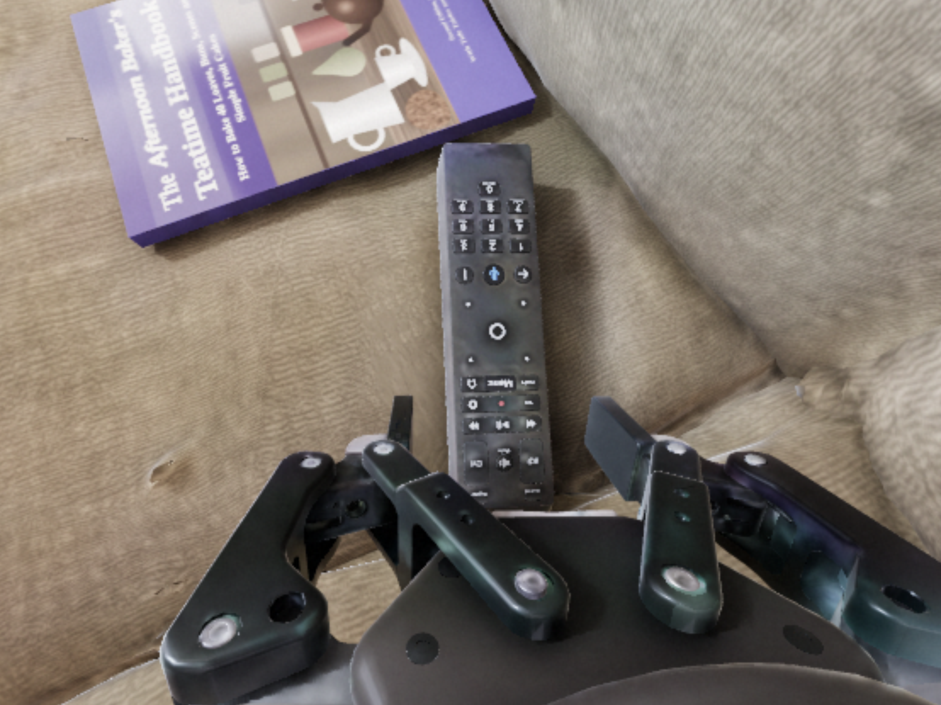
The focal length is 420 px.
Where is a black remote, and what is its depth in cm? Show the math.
Pixel: (490, 428)
Edges: (443, 330), (543, 325)
Span in the image = √((543 − 443)² + (330 − 325)²) = 100 px
Physical span ≈ 4.6 cm
Depth = focal length × physical span ÷ span in the image = 420 × 4.6 ÷ 100 = 19.3 cm
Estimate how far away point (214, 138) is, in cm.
22.7
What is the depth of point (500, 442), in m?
0.19
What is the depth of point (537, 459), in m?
0.19
